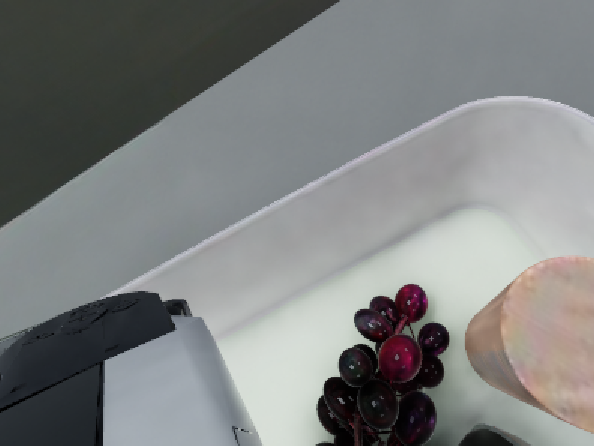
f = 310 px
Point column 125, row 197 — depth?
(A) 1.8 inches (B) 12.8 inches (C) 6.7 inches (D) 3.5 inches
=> (B) 12.8 inches
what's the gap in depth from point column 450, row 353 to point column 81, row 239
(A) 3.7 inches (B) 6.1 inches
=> (B) 6.1 inches
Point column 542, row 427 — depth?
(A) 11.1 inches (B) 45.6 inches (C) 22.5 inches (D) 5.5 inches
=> (D) 5.5 inches
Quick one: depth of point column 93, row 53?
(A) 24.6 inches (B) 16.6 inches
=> (B) 16.6 inches
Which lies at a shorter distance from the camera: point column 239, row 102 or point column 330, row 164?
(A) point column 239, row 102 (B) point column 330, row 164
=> (B) point column 330, row 164
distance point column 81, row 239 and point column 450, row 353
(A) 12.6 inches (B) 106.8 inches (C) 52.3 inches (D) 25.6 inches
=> (A) 12.6 inches
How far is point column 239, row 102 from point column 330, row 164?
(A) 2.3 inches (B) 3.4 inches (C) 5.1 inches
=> (C) 5.1 inches
